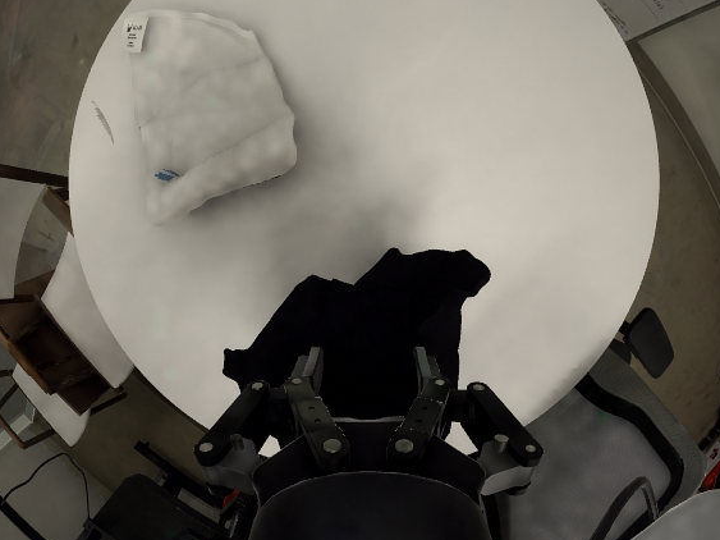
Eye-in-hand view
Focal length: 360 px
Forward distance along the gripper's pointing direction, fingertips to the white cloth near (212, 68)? 0.174 metres.
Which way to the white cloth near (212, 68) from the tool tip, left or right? Left.
